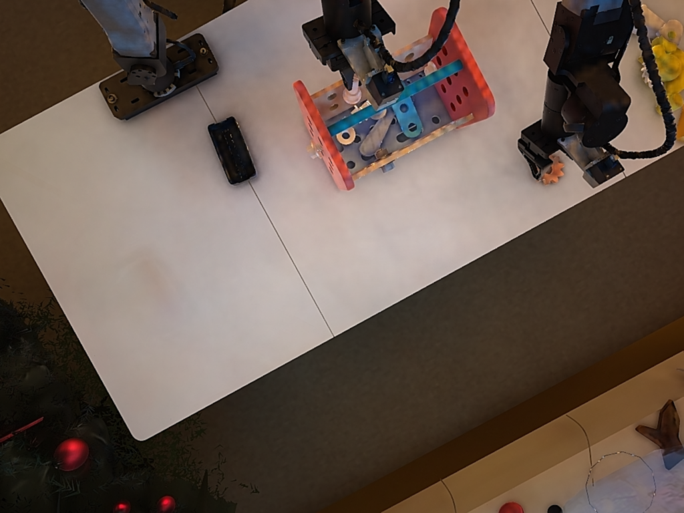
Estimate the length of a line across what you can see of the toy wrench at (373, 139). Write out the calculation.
True span ≈ 9.3 cm
Edges: (363, 155), (393, 110)
Apparent span = √((393 - 363)² + (155 - 110)²) = 54 px
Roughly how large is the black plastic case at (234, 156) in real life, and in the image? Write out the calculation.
True span ≈ 11.3 cm
Edges: (221, 122), (245, 182)
Apparent span = √((245 - 221)² + (182 - 122)²) = 65 px
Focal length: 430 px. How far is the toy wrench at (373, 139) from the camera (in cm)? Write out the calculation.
Depth = focal length · true span / apparent span = 430 · 9.3 / 54 = 74.1 cm
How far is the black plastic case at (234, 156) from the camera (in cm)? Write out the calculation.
Depth = focal length · true span / apparent span = 430 · 11.3 / 65 = 74.8 cm
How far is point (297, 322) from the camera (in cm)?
77.3
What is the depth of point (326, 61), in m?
0.539
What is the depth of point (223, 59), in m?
0.770
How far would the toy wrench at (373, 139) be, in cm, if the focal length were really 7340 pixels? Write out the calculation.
Depth = focal length · true span / apparent span = 7340 · 9.3 / 54 = 1264.1 cm
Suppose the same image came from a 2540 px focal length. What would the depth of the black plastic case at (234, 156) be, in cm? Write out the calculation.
Depth = focal length · true span / apparent span = 2540 · 11.3 / 65 = 441.6 cm
